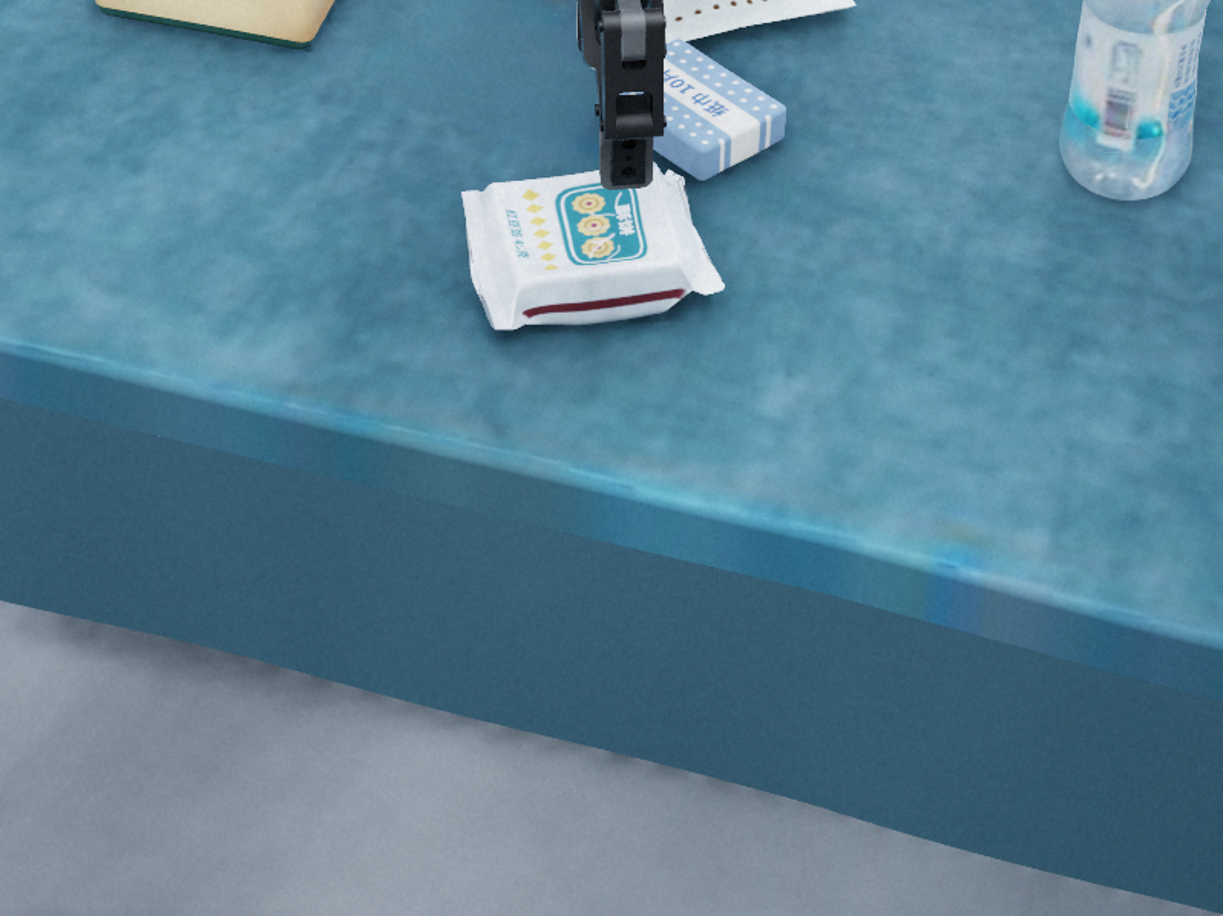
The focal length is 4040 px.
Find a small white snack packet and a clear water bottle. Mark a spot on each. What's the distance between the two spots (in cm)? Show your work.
Small white snack packet: at (577, 256), depth ≈ 176.2 cm
Clear water bottle: at (1133, 25), depth ≈ 177.0 cm
Offset across the image ≈ 26.4 cm
Depth offset = 177.0 - 176.2 = 0.8 cm
Straight-line distance = √(offset across the image² + depth offset²) = √(26.4² + 0.8²) = 26.4 cm
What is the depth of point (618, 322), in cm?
176.9
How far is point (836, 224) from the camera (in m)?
1.823
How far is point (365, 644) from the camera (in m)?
1.794
